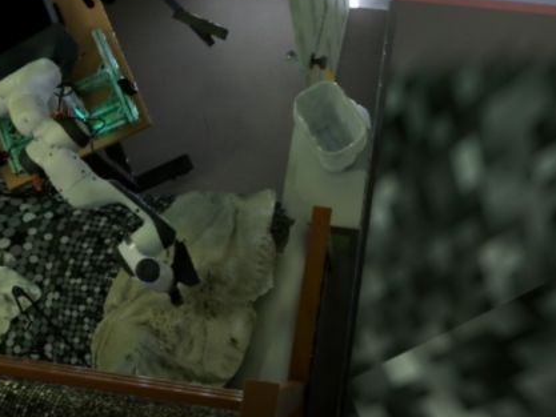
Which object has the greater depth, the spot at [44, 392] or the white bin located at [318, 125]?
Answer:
white bin located at [318, 125]
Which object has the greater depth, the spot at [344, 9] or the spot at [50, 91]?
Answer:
spot at [344, 9]
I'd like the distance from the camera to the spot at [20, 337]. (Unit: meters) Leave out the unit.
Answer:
2.36
